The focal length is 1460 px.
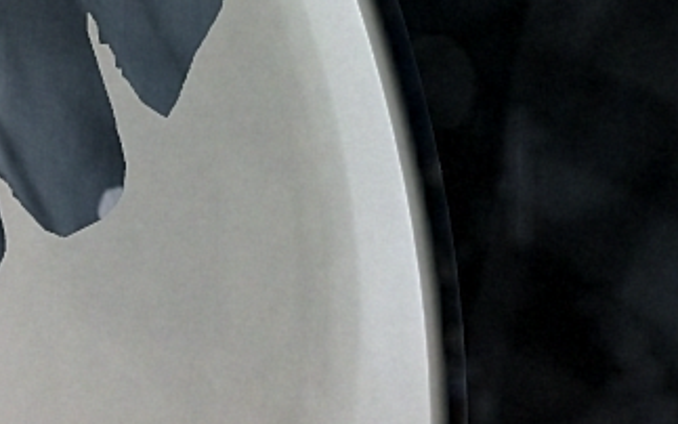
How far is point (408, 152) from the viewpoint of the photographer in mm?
112

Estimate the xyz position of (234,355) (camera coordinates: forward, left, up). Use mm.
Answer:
(165, 12, -16)

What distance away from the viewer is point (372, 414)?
0.143 meters

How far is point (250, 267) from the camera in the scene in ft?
0.524

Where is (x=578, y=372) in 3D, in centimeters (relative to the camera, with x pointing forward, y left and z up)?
(14.1, -2.3, -1.5)

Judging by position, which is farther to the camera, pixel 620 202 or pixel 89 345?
pixel 89 345

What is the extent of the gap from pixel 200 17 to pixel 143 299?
1.47 inches

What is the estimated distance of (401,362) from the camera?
0.130 m

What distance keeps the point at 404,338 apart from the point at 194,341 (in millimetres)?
47

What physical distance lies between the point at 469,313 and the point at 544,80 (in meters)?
0.027

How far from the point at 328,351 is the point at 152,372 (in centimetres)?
3.1

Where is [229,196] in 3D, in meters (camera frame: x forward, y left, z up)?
(0.159, 0.012, 0.002)

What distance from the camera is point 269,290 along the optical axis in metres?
0.159

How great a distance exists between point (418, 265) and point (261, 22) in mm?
43

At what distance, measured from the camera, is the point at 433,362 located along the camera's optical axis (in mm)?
117

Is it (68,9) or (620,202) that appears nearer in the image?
(620,202)

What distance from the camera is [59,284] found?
18.3 cm

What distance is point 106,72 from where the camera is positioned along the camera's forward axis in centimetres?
16.7

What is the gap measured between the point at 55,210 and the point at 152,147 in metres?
0.021

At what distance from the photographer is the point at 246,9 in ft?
0.490
